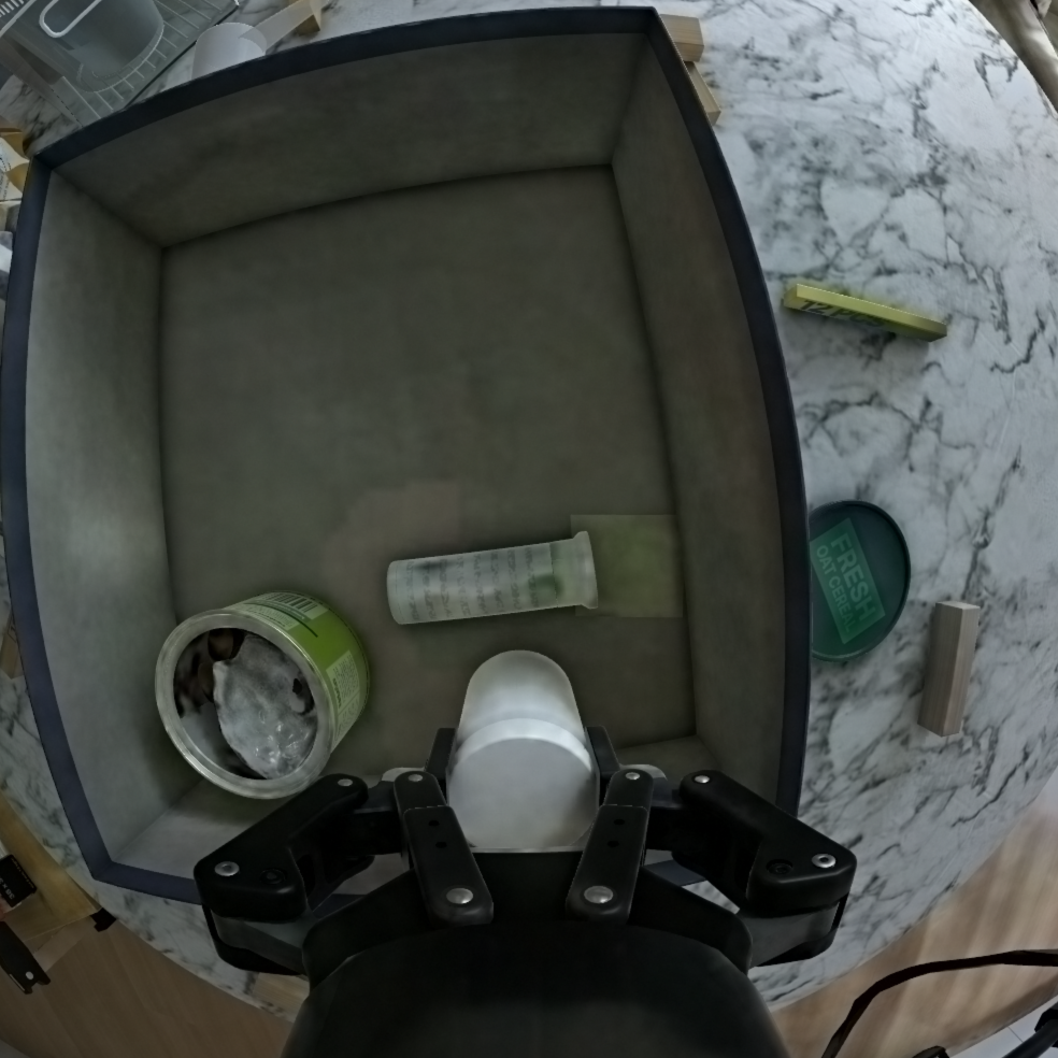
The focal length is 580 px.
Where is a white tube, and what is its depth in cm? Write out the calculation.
Position in the image: (530, 581)
Endpoints: (387, 590), (594, 569)
Apparent size = sqrt((594 - 387)**2 + (590 - 569)**2) = 208 px
Physical size ~ 8.7 cm
Distance = focal length * physical size / apparent size = 580 * 8.7 / 208 = 24.3 cm
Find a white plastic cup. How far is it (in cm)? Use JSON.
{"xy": [216, 55], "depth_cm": 25.0}
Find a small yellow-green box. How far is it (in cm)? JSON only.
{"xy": [837, 302], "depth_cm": 25.9}
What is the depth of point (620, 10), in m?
0.17
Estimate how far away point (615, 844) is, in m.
0.10
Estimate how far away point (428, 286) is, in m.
0.28
